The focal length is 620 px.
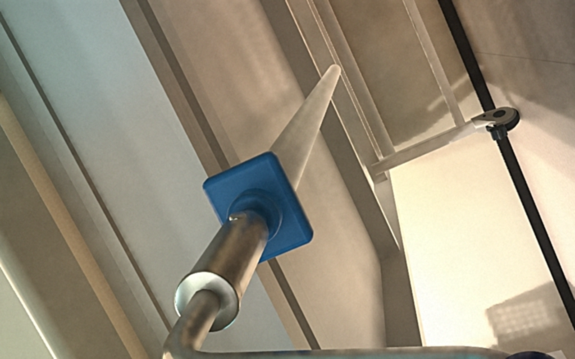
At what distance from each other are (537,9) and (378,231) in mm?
560

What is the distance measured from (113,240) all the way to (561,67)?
44.74 inches

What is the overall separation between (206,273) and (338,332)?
539mm

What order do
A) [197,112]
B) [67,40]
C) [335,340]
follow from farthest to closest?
[335,340], [197,112], [67,40]

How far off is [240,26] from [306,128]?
0.48 metres

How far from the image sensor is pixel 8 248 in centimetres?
28.9

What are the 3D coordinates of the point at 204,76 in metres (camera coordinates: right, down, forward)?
(-0.087, -0.108, 0.649)

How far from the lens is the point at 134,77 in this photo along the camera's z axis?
0.33 meters

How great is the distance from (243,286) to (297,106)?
3.132ft

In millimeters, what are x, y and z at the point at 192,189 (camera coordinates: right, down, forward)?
(-52, 5, 339)

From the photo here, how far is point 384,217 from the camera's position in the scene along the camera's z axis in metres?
1.36

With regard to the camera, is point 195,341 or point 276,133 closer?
point 195,341

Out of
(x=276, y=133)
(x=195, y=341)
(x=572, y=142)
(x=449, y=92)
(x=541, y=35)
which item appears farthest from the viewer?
(x=449, y=92)

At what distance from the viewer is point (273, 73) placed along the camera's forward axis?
106.8 cm

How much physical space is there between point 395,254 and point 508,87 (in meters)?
0.81

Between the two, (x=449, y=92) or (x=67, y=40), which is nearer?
(x=67, y=40)

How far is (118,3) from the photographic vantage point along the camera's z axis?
0.32 meters

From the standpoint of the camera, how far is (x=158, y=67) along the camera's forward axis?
334mm

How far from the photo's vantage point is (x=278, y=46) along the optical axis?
49.93 inches

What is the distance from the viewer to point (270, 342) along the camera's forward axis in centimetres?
35.5

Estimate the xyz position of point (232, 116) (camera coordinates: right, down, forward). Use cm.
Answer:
(-6.1, -7.0, 68.9)

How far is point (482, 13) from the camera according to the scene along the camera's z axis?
179.6 cm

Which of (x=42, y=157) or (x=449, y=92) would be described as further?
(x=449, y=92)
